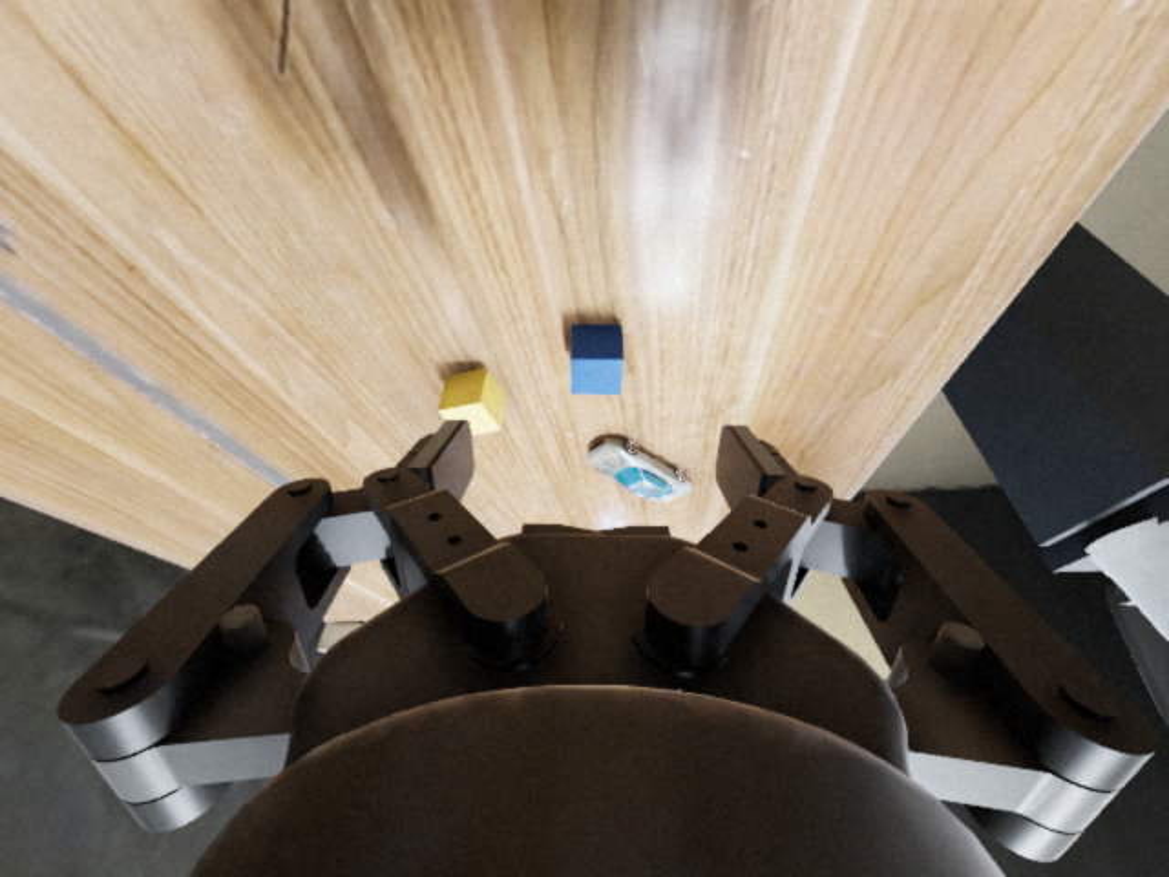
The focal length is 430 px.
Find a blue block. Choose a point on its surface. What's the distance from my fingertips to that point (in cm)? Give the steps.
Where the fingertips would meet: pixel (594, 440), depth ≈ 15.6 cm
Blue block: pixel (590, 369), depth ≈ 20.9 cm
Forward = object depth - fingertip depth = 20.9 - 15.6 = 5.3 cm
Right of the fingertips ≈ -0.1 cm
Down from the fingertips ≈ -3.4 cm
Distance = sqrt(forward^2 + right^2 + down^2) = sqrt(5.3^2 + (-0.1)^2 + (-3.4)^2) = 6.3 cm
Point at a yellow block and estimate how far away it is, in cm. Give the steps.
Position in the image: (481, 401)
Opposite edges: (440, 401), (503, 401)
Apparent size = 503 - 440 = 63 px
True size ≈ 3.5 cm
Depth = focal length * true size / apparent size = 430 * 3.5 / 63 = 23.9 cm
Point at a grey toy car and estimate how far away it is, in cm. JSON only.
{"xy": [640, 464], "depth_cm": 30.1}
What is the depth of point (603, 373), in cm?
21.1
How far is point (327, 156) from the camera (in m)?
0.157
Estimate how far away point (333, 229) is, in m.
0.180
